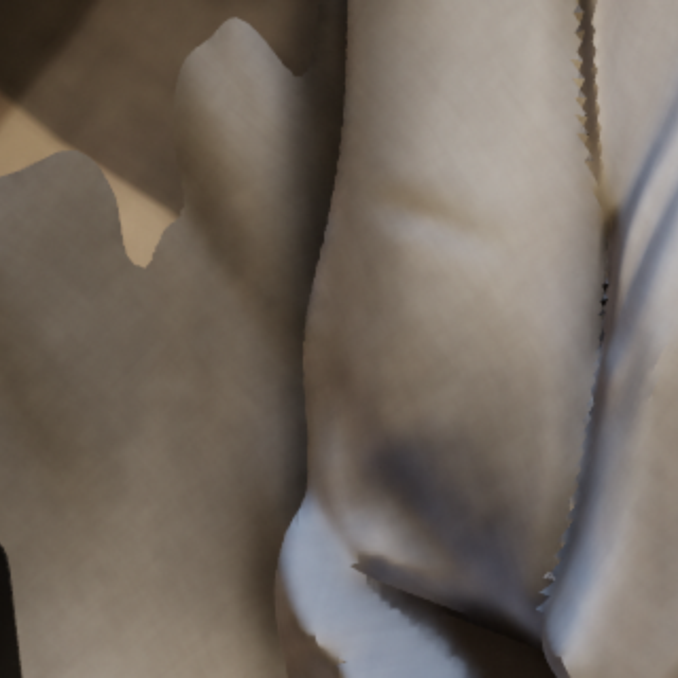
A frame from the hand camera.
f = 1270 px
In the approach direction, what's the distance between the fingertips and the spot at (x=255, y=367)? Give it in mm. 29 millimeters
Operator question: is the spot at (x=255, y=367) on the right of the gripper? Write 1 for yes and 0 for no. 0
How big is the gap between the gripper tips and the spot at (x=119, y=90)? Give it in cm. 7.0 centimeters
